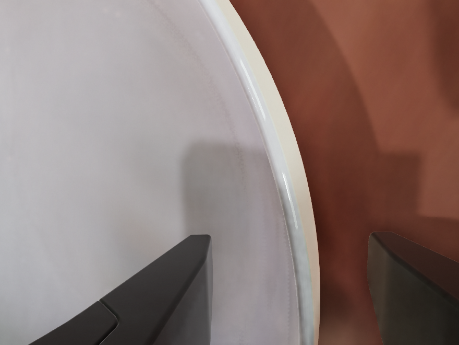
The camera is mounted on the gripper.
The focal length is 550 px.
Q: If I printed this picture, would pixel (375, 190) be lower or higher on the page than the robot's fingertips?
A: Pixel (375, 190) is higher in the picture.
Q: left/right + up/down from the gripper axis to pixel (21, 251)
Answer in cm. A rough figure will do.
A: Go 9 cm left and 4 cm down.
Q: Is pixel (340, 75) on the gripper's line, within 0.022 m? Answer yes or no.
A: no
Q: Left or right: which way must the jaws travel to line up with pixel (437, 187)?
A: Looks like right.
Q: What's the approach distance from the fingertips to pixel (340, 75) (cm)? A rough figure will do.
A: About 2 cm, forward only.
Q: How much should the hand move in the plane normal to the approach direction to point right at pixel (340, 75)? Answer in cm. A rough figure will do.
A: Shift 1 cm right and 3 cm up.
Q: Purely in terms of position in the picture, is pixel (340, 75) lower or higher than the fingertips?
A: Pixel (340, 75) is higher in the picture.
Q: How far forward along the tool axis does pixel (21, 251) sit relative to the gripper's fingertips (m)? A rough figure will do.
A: Roughly 0.08 m.
